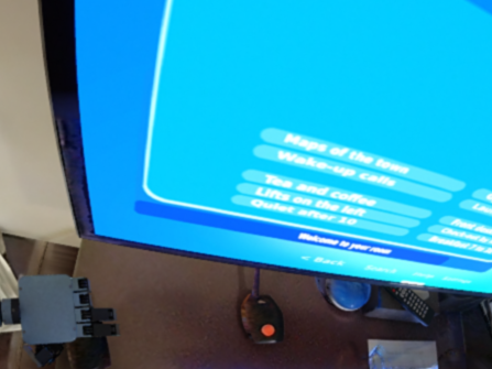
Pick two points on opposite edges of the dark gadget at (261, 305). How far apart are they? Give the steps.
True size ~ 7.7 cm
Opposite edges: (241, 305), (278, 305)
Size in pixels = 278 - 241 = 37 px
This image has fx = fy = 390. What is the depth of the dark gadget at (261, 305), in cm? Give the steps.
Depth = focal length * true size / size in pixels = 390 * 7.7 / 37 = 81.2 cm
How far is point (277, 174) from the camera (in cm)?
39.1
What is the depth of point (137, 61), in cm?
27.1
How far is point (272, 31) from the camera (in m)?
0.248
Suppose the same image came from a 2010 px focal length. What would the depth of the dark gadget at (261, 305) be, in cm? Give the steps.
Depth = focal length * true size / size in pixels = 2010 * 7.7 / 37 = 418.3 cm
